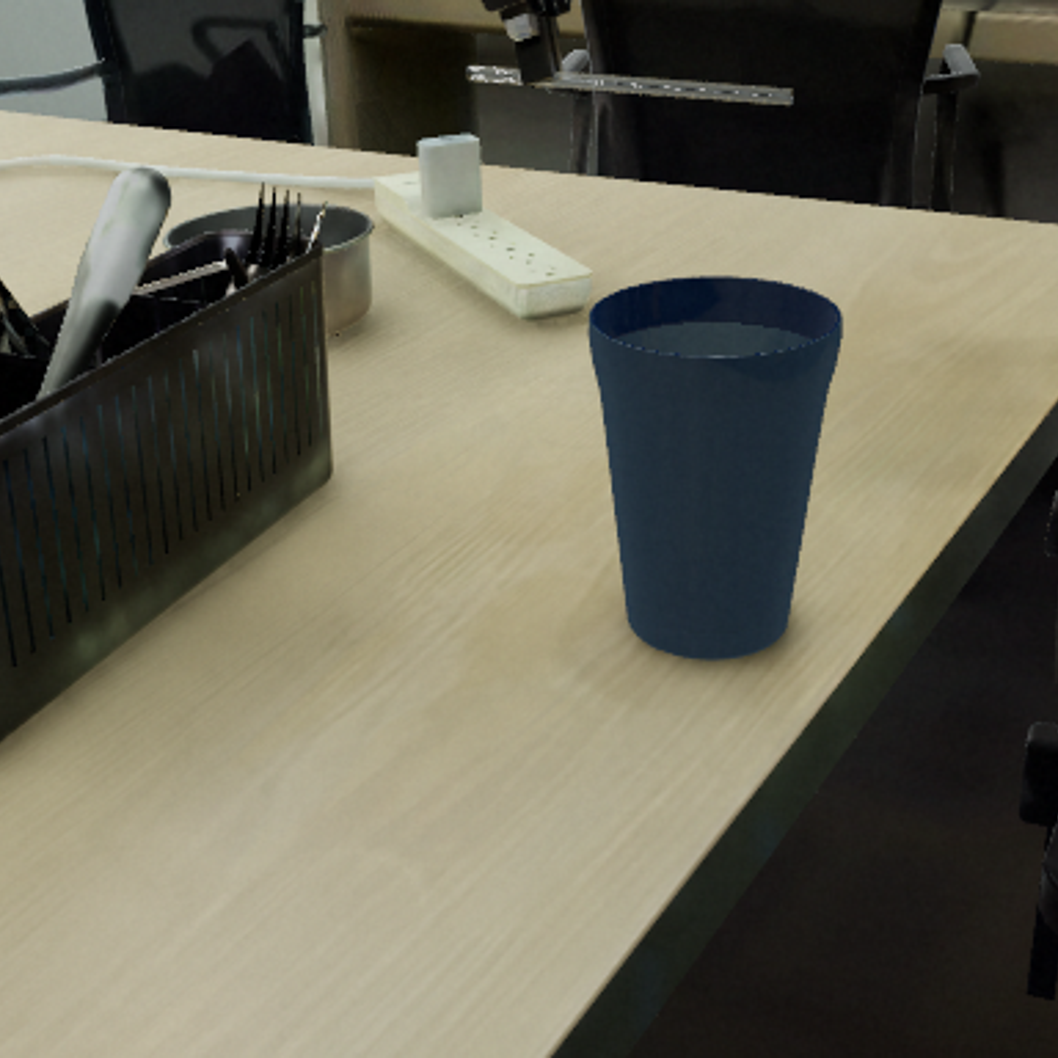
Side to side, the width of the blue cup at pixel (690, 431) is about seven centimetres.
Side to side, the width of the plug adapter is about four centimetres.
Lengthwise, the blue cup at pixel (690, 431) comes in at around fourteen centimetres.
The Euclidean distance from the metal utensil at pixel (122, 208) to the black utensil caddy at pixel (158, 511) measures twelve centimetres.
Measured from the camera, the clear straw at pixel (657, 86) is ninety-two centimetres away.
